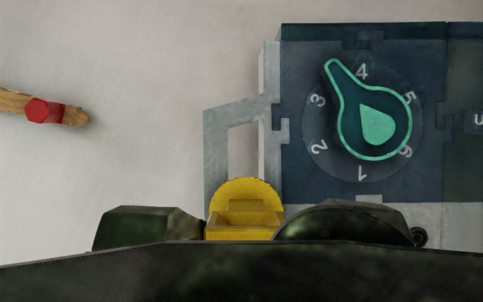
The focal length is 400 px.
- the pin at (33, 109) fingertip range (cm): 19.1
